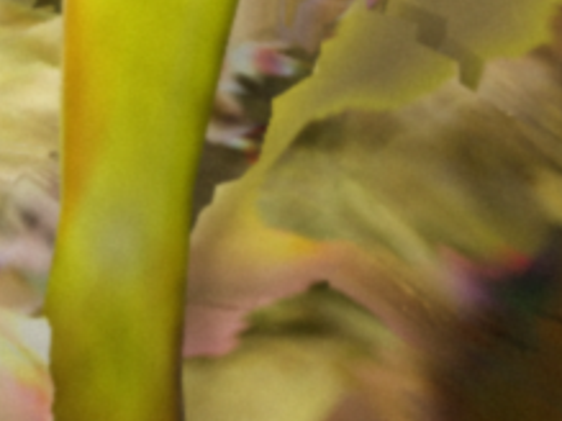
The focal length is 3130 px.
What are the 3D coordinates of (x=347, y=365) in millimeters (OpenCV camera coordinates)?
(6, 15, 302)

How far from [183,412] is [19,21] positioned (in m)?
0.07

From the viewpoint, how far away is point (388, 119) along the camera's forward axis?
31.8cm

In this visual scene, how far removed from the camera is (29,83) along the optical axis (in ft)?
1.09

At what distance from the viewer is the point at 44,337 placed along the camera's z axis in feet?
0.98

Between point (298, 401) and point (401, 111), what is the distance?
3.7 cm

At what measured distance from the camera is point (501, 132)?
1.065 feet

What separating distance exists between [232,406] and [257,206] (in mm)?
22

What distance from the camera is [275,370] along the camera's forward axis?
30.1 centimetres

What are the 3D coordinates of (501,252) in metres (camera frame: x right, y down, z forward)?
(0.022, 0.004, 0.316)

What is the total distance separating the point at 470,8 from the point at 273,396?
5.5 cm

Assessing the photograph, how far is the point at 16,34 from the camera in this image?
1.130ft

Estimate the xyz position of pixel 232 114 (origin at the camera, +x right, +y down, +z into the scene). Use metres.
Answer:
(-0.005, -0.010, 0.334)

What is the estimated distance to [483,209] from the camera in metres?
0.32

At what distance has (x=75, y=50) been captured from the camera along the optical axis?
0.32 meters

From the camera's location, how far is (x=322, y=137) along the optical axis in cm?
31.4
